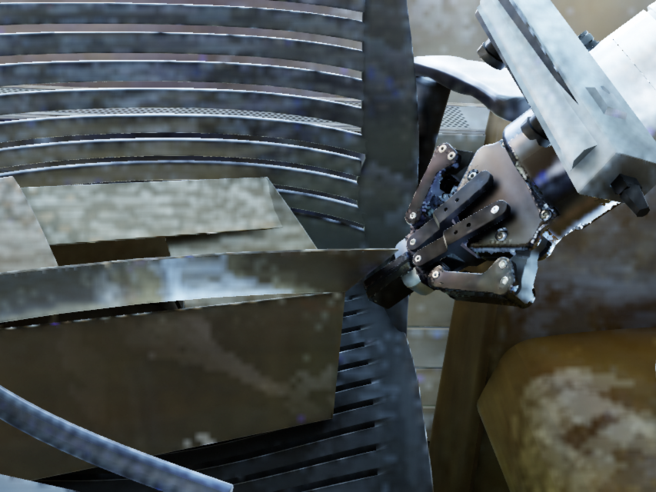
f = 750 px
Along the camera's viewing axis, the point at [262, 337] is 546mm out.
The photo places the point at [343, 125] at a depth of 784mm.
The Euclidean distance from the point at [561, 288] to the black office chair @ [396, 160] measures 227mm.
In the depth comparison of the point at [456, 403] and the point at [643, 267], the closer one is the point at [643, 267].
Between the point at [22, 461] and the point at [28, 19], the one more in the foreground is the point at [22, 461].
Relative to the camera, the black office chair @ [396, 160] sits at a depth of 688mm.
